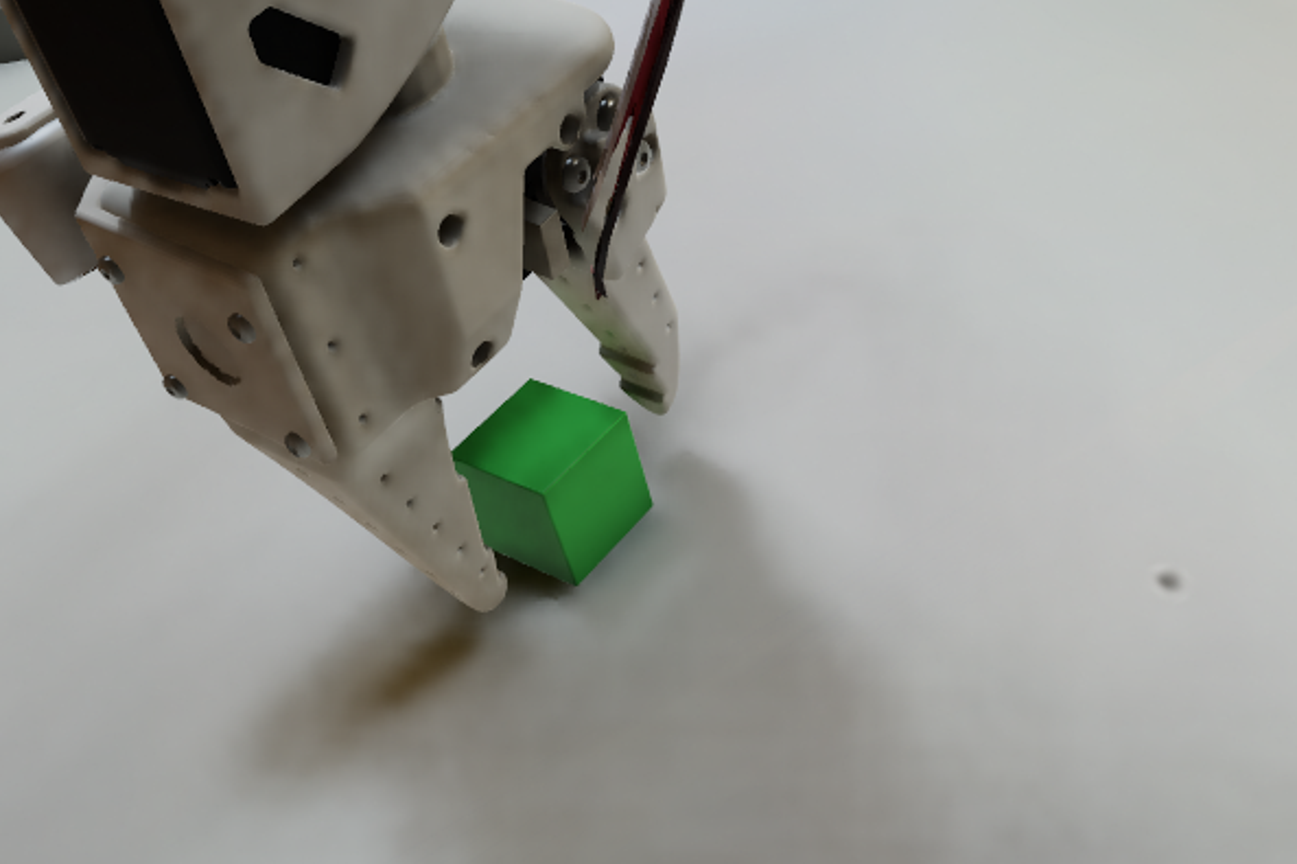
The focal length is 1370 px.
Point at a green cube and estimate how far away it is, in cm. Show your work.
Position in the image: (558, 501)
Edges: (488, 415), (620, 540)
Size in pixels = √((620 - 488)² + (540 - 415)²) = 182 px
Physical size ≈ 3.5 cm
Distance from the camera = focal length × physical size / size in pixels = 1370 × 3.5 / 182 = 26.3 cm
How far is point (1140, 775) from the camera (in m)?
0.214
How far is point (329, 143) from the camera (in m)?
0.160
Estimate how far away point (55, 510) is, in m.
0.309
